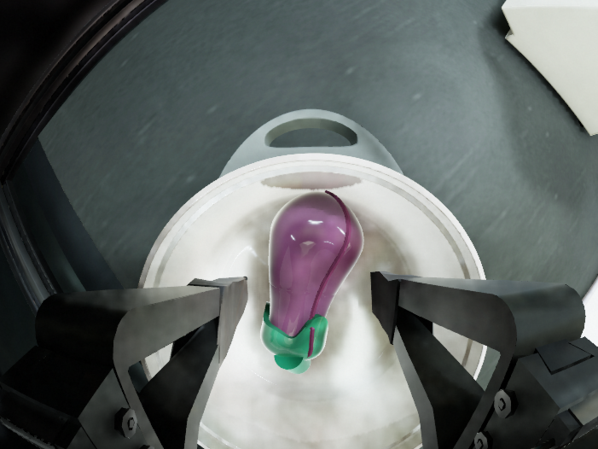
The distance between the lens and the purple toy eggplant at (321,240) is 9.9 cm.
In this image, the depth of pixel (287,261) is roughly 10.1 cm.
Pixel (516,212) appears at a camera distance of 13.3 cm.
Measured from the camera, pixel (194,77) is 13.8 cm away.
Of the two, pixel (239,86) and pixel (378,172), the farther is pixel (239,86).
The purple toy eggplant at (321,240) lies at a distance from pixel (516,212) of about 12.2 cm.
Pixel (238,381) appears at a camera distance of 12.4 cm.
The range from the camera to pixel (228,149) is 13.7 cm.
